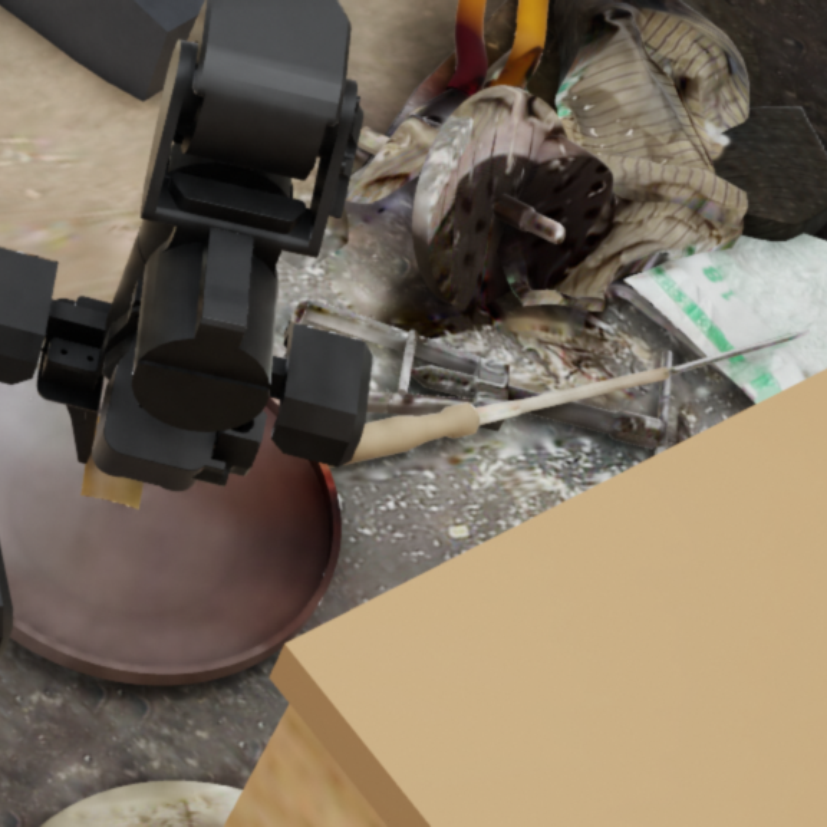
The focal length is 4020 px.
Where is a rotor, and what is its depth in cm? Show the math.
Location: (464, 251)
Endpoints: (486, 304), (492, 86)
Apparent size = sqrt((492 - 486)^2 + (304 - 86)^2) = 218 px
True size: about 11.6 cm
Depth = focal length * true size / apparent size = 4020 * 11.6 / 218 = 213.9 cm
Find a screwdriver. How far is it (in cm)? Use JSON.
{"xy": [467, 418], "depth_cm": 197.7}
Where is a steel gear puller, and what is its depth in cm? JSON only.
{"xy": [478, 371], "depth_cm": 201.0}
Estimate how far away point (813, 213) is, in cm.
212.1
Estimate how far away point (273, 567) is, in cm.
190.0
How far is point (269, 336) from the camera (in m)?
1.658
